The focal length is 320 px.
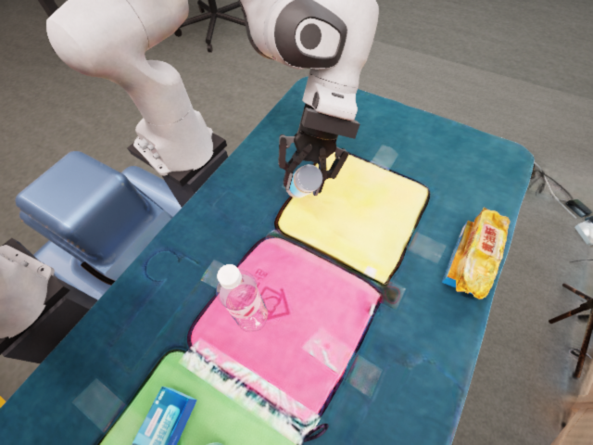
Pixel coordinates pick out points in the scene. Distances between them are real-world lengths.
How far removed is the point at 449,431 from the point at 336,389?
19.2 cm

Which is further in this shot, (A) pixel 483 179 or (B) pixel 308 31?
(A) pixel 483 179

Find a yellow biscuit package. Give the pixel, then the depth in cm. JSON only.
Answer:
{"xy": [484, 240], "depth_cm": 62.3}

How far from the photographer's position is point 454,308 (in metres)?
0.633

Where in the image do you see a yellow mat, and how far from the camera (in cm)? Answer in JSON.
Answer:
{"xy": [341, 229], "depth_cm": 73.0}

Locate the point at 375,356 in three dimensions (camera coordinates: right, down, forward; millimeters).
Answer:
(146, 246, 593)

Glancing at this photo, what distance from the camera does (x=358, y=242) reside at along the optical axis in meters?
0.711

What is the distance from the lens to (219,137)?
87.0cm

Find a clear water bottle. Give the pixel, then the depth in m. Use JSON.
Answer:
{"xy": [242, 304], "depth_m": 0.474}

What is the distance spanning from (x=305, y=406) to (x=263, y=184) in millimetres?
495

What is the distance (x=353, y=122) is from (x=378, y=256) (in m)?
0.300

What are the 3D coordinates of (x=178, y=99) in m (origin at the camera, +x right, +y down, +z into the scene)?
(-0.250, -0.260, 0.683)

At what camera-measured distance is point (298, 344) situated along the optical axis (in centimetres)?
60.6

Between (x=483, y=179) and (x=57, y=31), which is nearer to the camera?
(x=57, y=31)

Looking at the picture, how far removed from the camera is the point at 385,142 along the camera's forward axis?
866 mm

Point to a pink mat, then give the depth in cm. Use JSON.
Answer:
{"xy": [310, 294], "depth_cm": 65.5}

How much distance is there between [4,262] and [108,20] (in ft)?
1.557

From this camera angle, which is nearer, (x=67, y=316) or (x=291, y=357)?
(x=291, y=357)

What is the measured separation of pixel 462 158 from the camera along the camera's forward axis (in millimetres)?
827

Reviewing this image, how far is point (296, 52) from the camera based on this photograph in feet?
1.517

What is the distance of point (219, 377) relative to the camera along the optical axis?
58.2 centimetres
